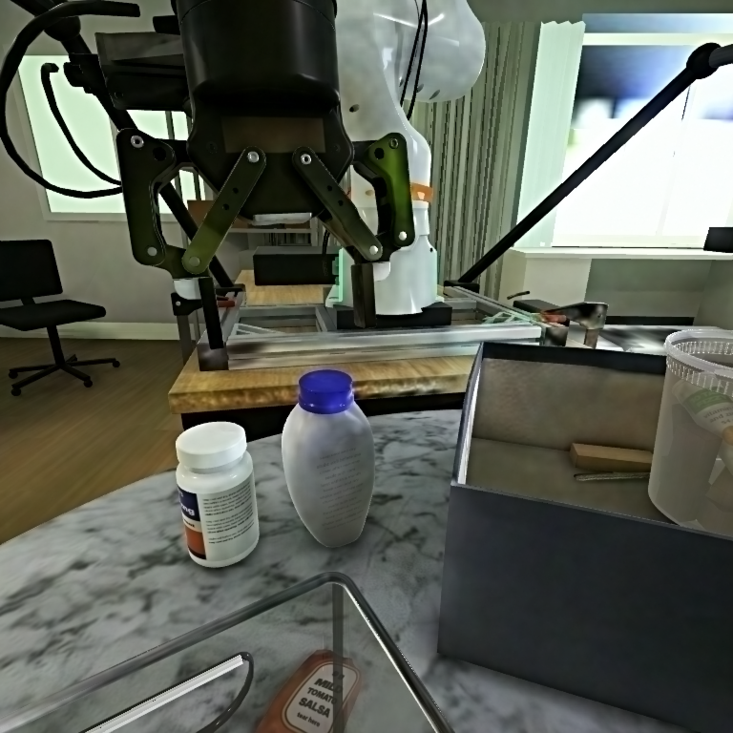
I'd like to know the width of the white container located at x=344, y=443. Use cm.
6.6 cm
Depth-wise, the wooden block located at x=598, y=456 or the white medicine bottle located at x=224, y=525: which comes first?
the white medicine bottle
Calculate the distance from the white medicine bottle located at x=224, y=525 to the wooden block located at x=598, y=456. Use cm.
35.6 cm
Please report the distance between the lens and the white container located at x=344, y=443. Use cm.
29.3 cm
